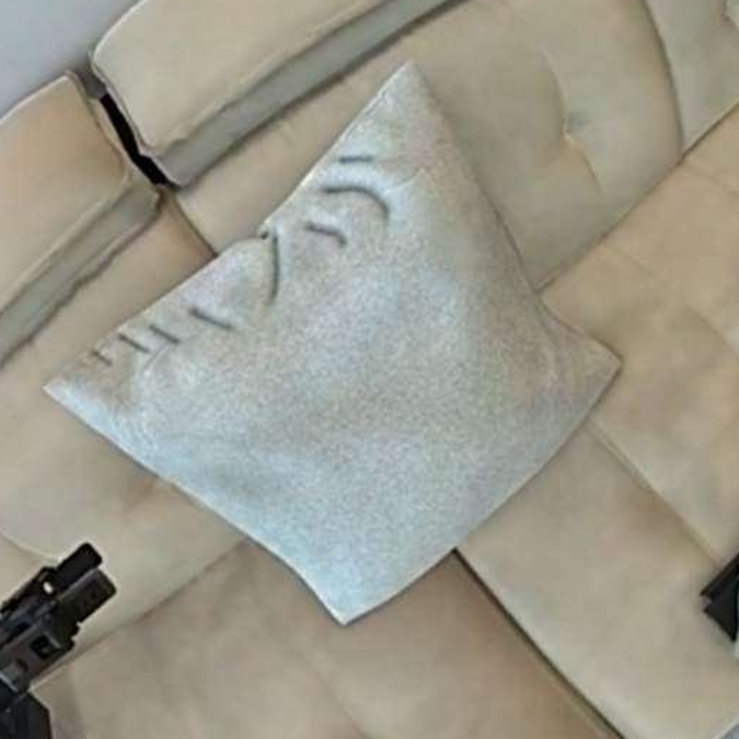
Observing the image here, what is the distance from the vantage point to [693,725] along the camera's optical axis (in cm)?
45.8

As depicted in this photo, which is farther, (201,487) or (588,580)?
(588,580)

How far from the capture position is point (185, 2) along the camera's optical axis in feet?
1.334

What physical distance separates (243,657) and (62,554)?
0.247 meters

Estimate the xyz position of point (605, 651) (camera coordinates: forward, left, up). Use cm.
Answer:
(51.6, -25.3, -32.0)

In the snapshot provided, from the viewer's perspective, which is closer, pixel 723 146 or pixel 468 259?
pixel 468 259

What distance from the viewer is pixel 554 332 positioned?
0.510 m

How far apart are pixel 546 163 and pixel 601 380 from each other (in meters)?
0.247

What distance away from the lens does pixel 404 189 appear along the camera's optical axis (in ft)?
1.263

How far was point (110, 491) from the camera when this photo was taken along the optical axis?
1.756ft

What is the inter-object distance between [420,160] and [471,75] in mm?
175

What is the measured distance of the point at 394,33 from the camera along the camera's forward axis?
47.9cm

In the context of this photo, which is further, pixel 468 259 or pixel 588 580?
pixel 588 580

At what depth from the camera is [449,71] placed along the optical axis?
1.574 feet

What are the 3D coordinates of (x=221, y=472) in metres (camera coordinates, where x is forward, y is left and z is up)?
(0.408, 0.114, -0.081)

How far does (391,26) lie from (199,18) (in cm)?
19.1

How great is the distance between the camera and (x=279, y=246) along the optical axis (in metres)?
0.415
